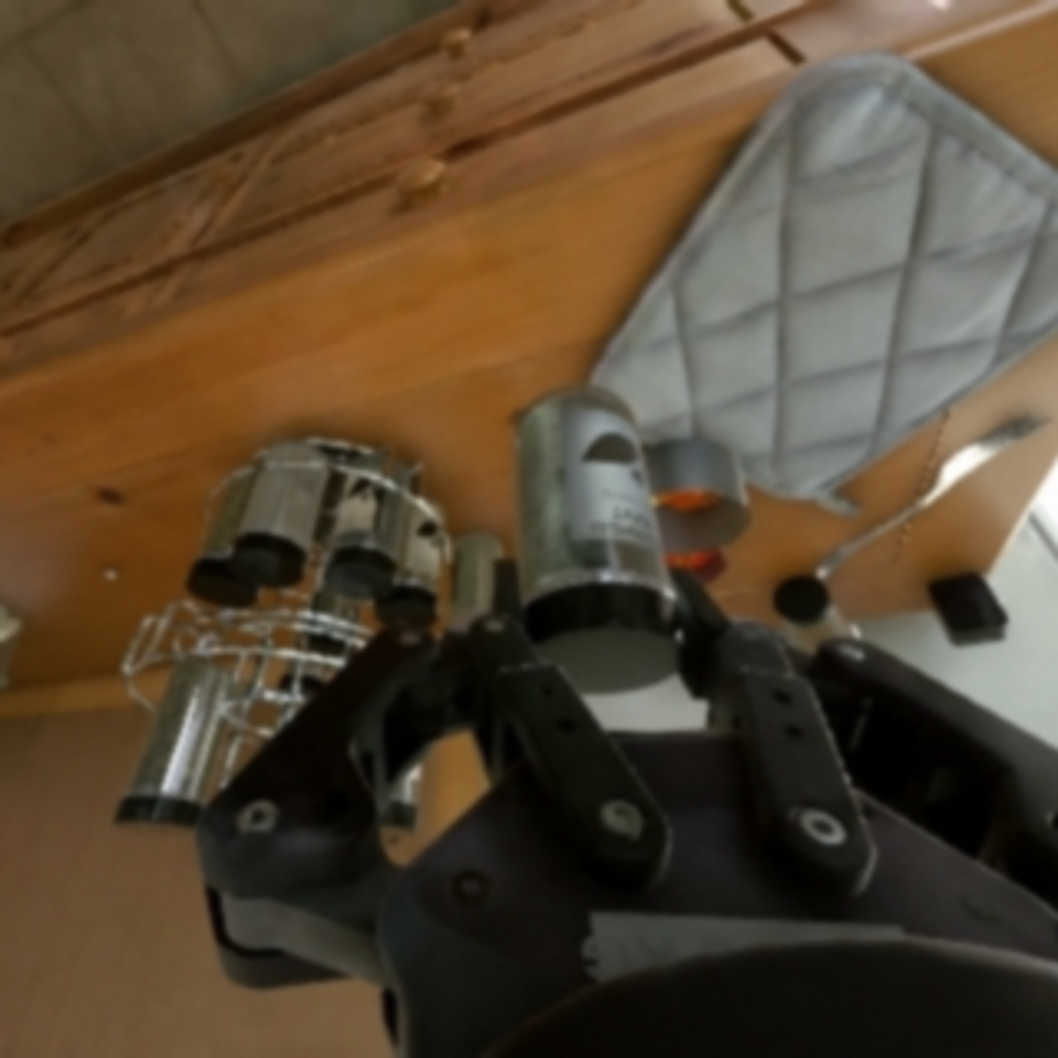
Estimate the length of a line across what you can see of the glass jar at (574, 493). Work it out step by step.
Physical span ≈ 4.0 cm
Edges: (516, 497), (651, 489)
Span in the image = √((651 − 516)² + (497 − 489)²) = 135 px
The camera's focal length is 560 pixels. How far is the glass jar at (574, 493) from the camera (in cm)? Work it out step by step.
Distance = focal length × physical span / span in the image = 560 × 4.0 / 135 = 16.6 cm
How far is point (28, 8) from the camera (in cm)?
88.0
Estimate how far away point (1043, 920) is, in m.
0.067
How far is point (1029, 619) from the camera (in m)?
0.537
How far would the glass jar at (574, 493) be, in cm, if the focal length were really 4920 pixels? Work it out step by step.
Distance = focal length × physical span / span in the image = 4920 × 4.0 / 135 = 145.8 cm
